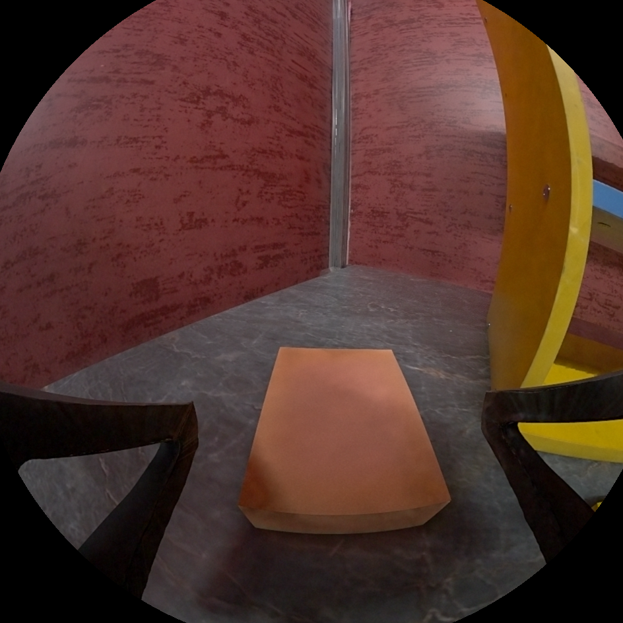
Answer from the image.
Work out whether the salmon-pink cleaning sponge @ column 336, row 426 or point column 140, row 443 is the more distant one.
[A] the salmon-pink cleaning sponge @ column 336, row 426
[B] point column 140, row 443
[A] the salmon-pink cleaning sponge @ column 336, row 426
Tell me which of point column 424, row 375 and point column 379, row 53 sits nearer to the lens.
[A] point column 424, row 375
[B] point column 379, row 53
[A] point column 424, row 375
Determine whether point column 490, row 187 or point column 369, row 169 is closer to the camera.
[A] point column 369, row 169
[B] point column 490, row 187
[B] point column 490, row 187
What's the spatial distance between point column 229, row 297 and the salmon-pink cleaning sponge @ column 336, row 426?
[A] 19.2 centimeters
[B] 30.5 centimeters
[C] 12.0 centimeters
[B] 30.5 centimeters
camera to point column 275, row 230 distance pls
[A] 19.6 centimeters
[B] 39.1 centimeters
[B] 39.1 centimeters
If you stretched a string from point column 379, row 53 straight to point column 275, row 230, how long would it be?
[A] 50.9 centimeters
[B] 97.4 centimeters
[A] 50.9 centimeters
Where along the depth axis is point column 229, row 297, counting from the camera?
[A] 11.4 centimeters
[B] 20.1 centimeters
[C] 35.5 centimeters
[C] 35.5 centimeters
